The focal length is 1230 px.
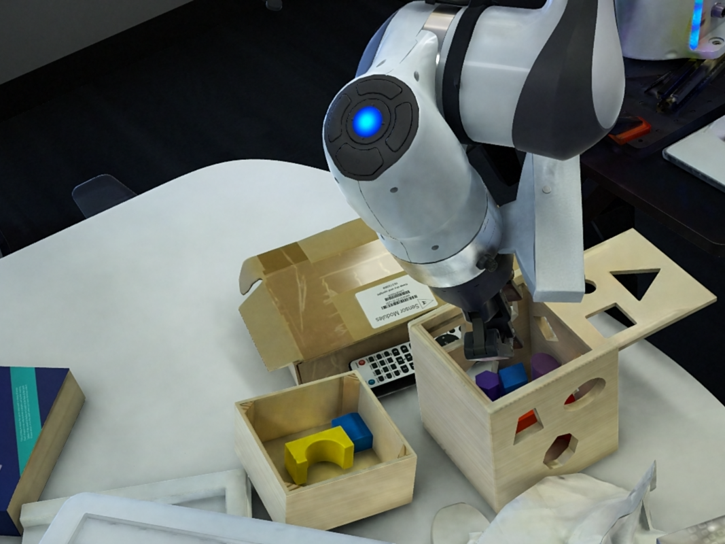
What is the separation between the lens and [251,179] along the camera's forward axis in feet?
5.238

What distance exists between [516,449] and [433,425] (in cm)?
12.8

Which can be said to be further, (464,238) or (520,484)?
(520,484)

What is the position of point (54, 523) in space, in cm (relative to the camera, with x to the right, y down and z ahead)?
(-26.1, 21.3, 104.4)

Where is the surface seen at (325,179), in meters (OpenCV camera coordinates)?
(-0.047, -0.118, 1.575)

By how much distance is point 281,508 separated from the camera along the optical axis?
110.3 cm

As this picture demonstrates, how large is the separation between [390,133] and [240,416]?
0.452 metres

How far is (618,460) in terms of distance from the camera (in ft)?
3.849

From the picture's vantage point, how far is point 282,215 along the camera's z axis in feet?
5.021

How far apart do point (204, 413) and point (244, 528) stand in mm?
293

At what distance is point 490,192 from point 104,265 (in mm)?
1379

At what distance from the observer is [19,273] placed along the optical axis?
1.511m

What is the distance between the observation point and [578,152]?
84.3cm

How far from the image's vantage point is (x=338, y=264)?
4.394ft

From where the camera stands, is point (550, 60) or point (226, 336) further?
point (226, 336)

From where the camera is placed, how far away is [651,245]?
1201 millimetres

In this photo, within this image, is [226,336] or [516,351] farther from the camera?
[226,336]
